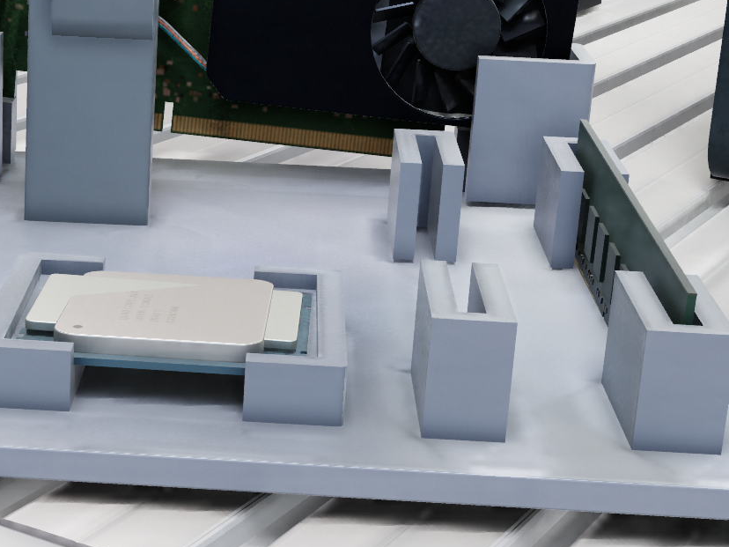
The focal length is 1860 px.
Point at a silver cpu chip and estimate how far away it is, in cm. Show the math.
Location: (71, 312)
Endpoints: (28, 313), (308, 331)
Span in the image = √((308 - 28)² + (331 - 313)²) = 281 px
Real span ≈ 5.2 cm
Distance from the camera = focal length × real span / span in the image = 1860 × 5.2 / 281 = 34.4 cm
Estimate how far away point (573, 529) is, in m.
0.327
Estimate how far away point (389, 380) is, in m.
0.347
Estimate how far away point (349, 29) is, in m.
0.472
